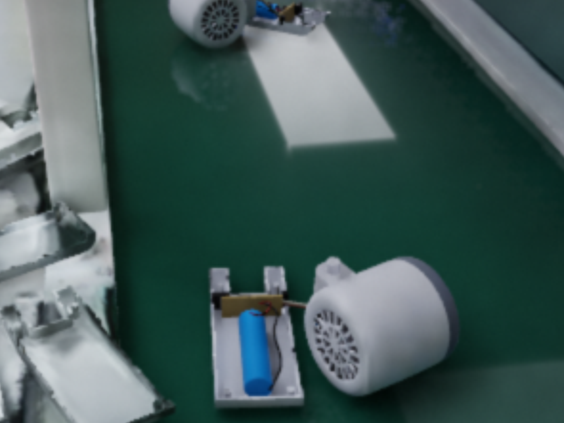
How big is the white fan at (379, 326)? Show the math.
True size ≈ 7.1 cm
Opposite edges: (306, 326), (458, 326)
Size in the image = 458 - 306 = 152 px
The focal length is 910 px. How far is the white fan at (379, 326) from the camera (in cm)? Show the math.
Depth = focal length · true size / size in the image = 910 · 7.1 / 152 = 42.5 cm
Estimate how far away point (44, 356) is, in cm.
42.8
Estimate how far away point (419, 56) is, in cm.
77.4
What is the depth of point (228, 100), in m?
0.70
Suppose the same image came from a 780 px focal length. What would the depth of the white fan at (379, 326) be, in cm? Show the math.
Depth = focal length · true size / size in the image = 780 · 7.1 / 152 = 36.4 cm
